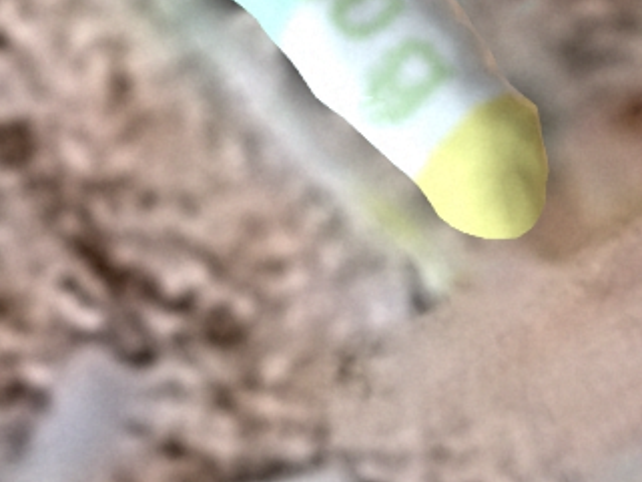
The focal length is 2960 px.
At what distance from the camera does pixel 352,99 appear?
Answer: 77.7 centimeters
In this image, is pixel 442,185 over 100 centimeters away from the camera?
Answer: No
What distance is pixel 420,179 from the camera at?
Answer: 77.9 centimeters
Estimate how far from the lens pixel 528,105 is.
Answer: 78.3 centimeters
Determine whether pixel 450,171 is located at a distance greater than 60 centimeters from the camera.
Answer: Yes
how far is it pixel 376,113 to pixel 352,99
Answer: 0.7 centimeters
